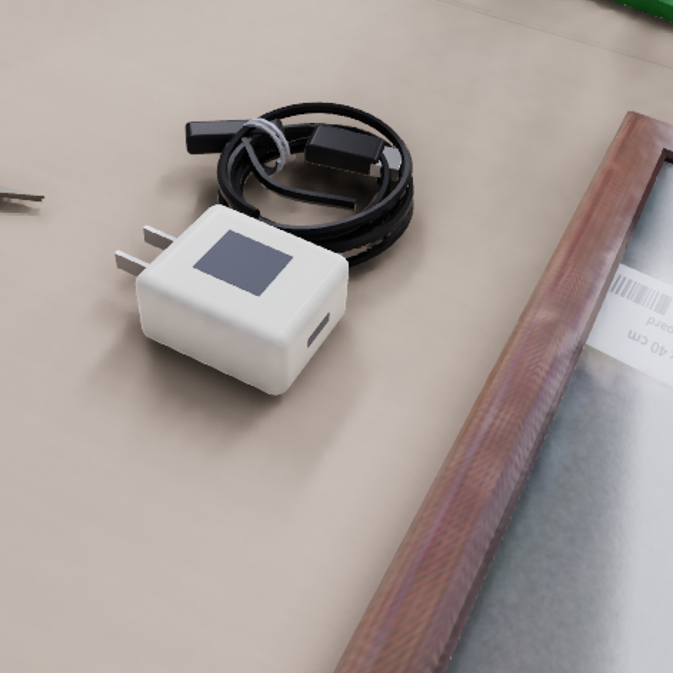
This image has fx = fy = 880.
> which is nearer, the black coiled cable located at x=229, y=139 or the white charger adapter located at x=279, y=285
white charger adapter
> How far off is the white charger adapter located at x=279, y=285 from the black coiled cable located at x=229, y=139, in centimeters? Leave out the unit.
7.9
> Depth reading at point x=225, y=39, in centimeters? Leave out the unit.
37.6
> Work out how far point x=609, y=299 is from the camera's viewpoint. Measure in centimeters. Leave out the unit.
27.2
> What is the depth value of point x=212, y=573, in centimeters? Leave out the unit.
22.8
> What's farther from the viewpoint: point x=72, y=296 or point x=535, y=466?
point x=72, y=296
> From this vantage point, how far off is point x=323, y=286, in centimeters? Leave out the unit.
25.4
